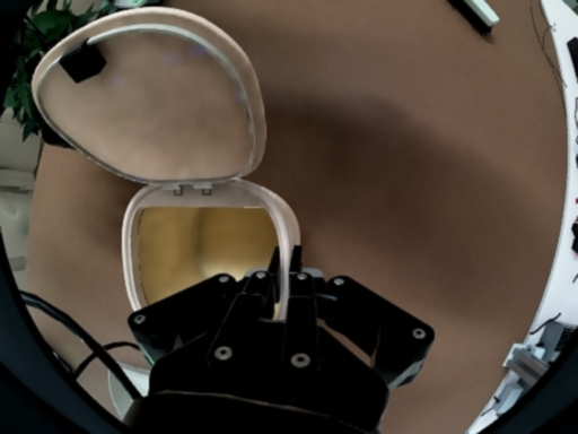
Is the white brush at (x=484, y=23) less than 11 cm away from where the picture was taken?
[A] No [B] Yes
[A]
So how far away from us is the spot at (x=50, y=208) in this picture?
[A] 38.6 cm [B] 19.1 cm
[A]
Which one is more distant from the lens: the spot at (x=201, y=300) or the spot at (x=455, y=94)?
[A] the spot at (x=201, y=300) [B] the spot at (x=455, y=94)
[B]
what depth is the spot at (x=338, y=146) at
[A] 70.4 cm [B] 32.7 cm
[B]
